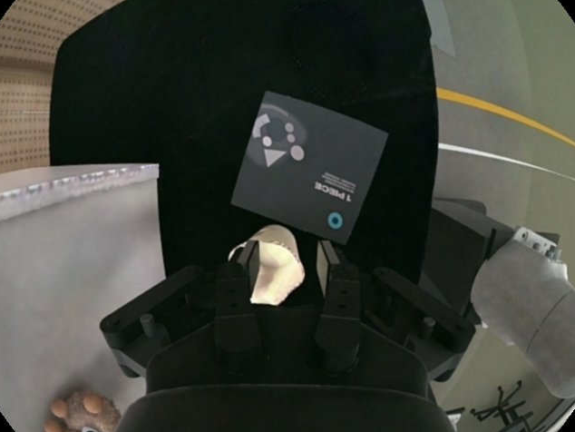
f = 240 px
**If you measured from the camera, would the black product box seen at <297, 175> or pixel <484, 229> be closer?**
black product box seen at <297, 175>

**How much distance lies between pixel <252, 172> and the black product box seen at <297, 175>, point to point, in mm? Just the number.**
38

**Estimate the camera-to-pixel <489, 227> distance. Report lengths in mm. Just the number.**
318

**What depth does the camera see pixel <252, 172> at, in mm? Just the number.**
194

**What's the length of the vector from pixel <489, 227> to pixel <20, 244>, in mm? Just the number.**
580

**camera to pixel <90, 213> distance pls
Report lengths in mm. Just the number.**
151

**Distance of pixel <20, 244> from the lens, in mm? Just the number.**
83

